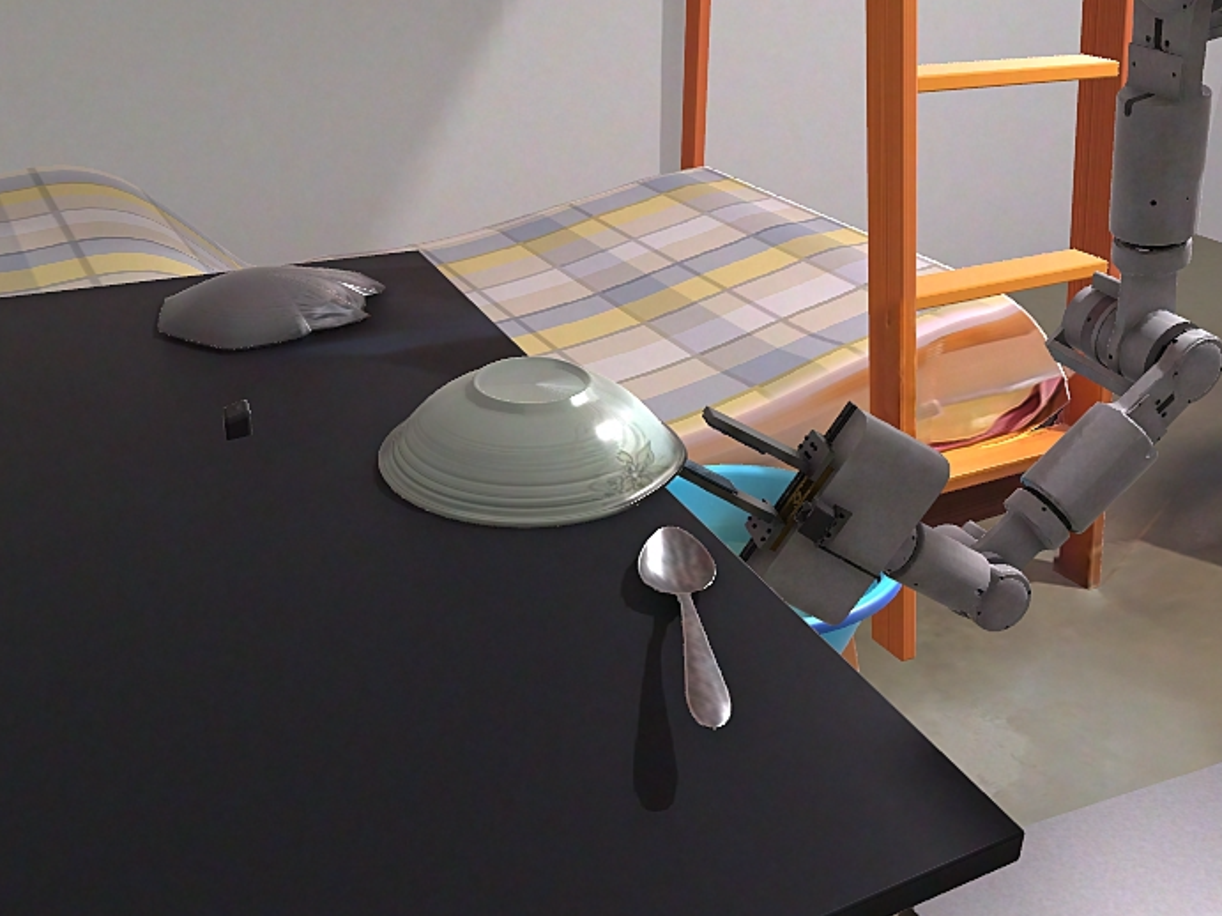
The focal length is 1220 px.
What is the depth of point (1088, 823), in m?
1.169
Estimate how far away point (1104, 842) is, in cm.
114.7
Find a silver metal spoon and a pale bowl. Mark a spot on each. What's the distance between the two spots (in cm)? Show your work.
Silver metal spoon: at (660, 563), depth ≈ 71.4 cm
Pale bowl: at (492, 425), depth ≈ 77.9 cm
Offset across the image ≈ 13.8 cm
Depth offset = 77.9 - 71.4 = 6.5 cm
Distance = sqrt(offset across the image^2 + depth offset^2) = sqrt(13.8^2 + 6.5^2) = 15.3 cm
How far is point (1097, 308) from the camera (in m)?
1.119
